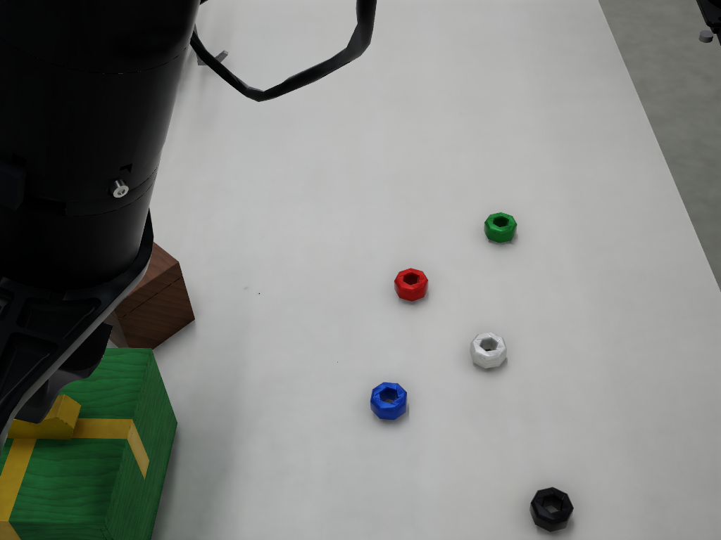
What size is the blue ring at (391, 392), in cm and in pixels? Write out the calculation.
Real span ≈ 1.9 cm
Opposite edges: (387, 419), (390, 382)
Span in the image = √((390 − 387)² + (419 − 382)²) = 37 px
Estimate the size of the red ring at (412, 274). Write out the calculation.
Real span ≈ 2.0 cm
Opposite edges: (394, 280), (428, 288)
Span in the image = √((428 − 394)² + (288 − 280)²) = 35 px
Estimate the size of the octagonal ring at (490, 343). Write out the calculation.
Real span ≈ 1.9 cm
Opposite edges: (470, 352), (506, 347)
Span in the image = √((506 − 470)² + (352 − 347)²) = 36 px
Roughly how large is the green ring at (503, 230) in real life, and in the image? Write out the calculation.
Real span ≈ 2.0 cm
Opposite edges: (484, 222), (515, 232)
Span in the image = √((515 − 484)² + (232 − 222)²) = 33 px
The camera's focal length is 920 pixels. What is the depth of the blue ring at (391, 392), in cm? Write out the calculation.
Depth = focal length × real span / span in the image = 920 × 1.9 / 37 = 47.2 cm
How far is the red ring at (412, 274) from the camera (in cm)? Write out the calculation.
Depth = focal length × real span / span in the image = 920 × 2.0 / 35 = 52.6 cm
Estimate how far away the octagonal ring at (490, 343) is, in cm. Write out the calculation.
Depth = focal length × real span / span in the image = 920 × 1.9 / 36 = 48.6 cm
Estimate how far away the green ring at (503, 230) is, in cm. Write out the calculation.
Depth = focal length × real span / span in the image = 920 × 2.0 / 33 = 55.8 cm
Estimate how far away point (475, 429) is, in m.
0.46
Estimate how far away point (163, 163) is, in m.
0.62
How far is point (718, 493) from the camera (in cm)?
42.9
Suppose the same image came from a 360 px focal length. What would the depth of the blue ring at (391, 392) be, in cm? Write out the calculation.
Depth = focal length × real span / span in the image = 360 × 1.9 / 37 = 18.5 cm
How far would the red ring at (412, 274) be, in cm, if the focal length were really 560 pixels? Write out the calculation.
Depth = focal length × real span / span in the image = 560 × 2.0 / 35 = 32.0 cm
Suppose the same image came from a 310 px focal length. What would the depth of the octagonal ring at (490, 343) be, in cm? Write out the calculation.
Depth = focal length × real span / span in the image = 310 × 1.9 / 36 = 16.4 cm
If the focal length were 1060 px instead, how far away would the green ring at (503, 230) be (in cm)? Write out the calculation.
Depth = focal length × real span / span in the image = 1060 × 2.0 / 33 = 64.2 cm
